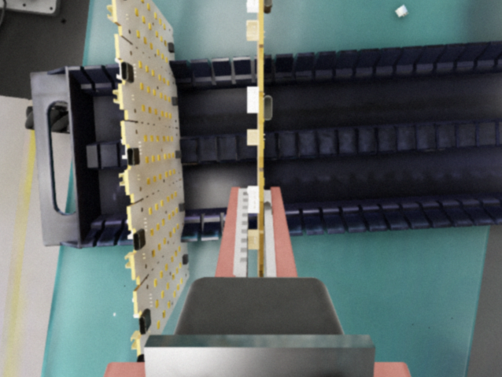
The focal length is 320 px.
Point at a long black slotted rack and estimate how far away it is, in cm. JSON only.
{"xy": [446, 157], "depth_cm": 26.9}
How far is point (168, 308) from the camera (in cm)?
20.0
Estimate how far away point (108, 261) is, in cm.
27.8
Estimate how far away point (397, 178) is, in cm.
27.0
